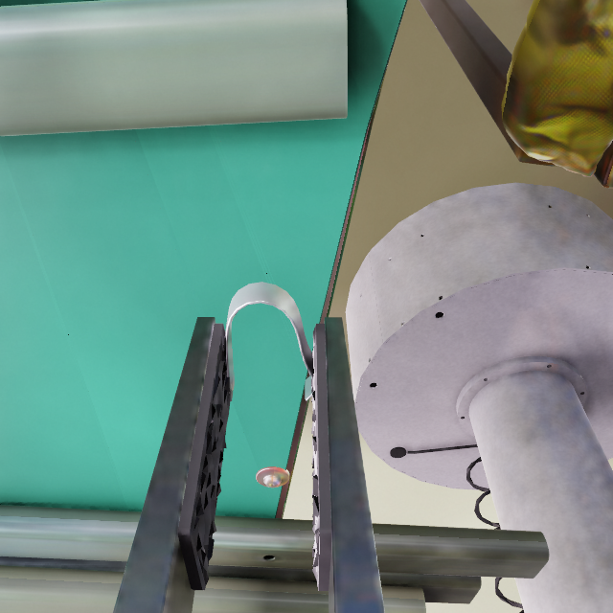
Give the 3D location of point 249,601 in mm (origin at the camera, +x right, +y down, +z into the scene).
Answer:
(-28, 145, 286)

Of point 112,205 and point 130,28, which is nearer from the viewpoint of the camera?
point 130,28

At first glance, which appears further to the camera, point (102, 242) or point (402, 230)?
point (402, 230)

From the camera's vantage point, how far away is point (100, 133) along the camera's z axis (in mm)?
159

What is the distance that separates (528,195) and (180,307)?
2.585ft

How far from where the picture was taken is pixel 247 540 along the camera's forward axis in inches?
10.91

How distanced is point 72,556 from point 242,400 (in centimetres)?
13.0

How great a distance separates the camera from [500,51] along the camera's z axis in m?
0.418

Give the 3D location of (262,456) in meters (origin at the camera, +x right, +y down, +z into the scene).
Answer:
(-0.019, 0.066, 0.257)

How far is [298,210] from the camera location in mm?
176

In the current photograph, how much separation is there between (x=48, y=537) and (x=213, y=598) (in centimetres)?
8.3

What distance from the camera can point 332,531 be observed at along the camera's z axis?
95 mm

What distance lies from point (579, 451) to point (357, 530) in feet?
2.432

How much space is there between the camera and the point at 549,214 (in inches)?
32.99

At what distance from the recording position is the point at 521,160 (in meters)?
0.335

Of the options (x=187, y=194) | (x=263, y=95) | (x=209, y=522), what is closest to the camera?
(x=209, y=522)

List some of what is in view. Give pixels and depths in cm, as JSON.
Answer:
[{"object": "curved metal clip", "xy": [255, 291], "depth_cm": 12.6}, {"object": "grey metal bar", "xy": [509, 556], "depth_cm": 28.8}]

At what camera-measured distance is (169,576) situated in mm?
90
